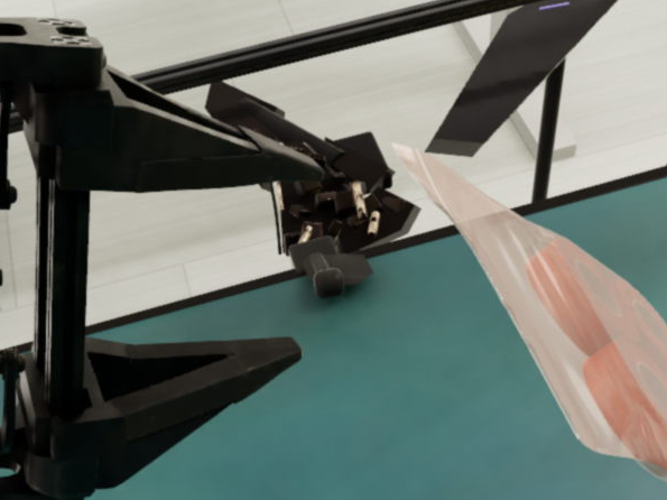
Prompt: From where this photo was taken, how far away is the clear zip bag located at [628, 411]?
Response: Looks like 0.384 meters.

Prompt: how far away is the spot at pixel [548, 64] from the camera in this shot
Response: Estimated at 1.191 meters.

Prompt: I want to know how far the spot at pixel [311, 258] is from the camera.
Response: The camera is 0.868 meters from the spot at pixel [311, 258].

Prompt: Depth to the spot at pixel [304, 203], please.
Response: I'd estimate 0.956 meters.

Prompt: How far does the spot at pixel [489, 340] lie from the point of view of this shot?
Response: The depth is 0.808 meters.

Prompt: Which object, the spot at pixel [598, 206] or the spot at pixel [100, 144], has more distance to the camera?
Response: I'd go with the spot at pixel [598, 206].

